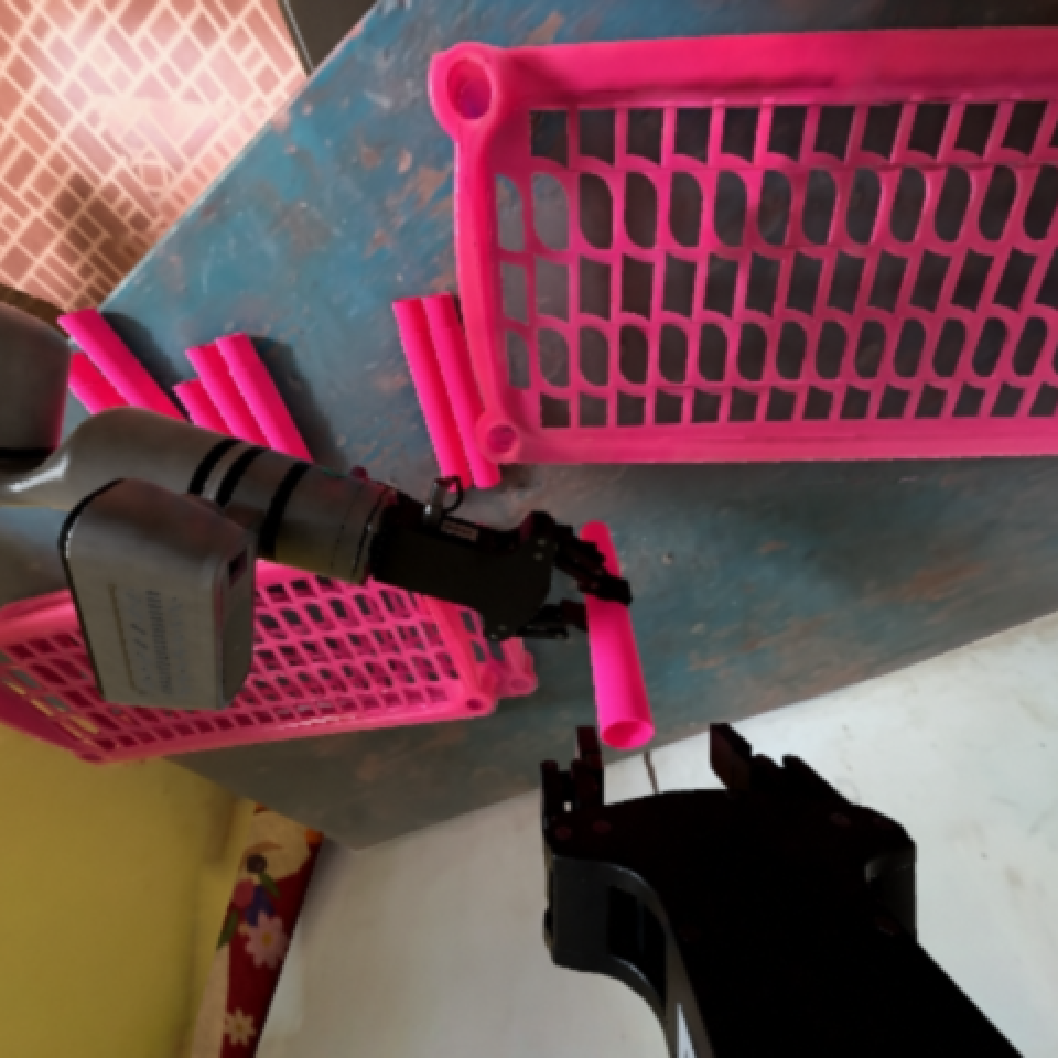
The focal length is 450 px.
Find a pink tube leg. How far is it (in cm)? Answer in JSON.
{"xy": [609, 631], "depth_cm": 25.2}
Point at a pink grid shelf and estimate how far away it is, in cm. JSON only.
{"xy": [915, 65], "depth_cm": 26.5}
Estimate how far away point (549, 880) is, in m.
0.108
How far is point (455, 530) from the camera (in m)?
0.249
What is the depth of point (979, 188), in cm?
29.5
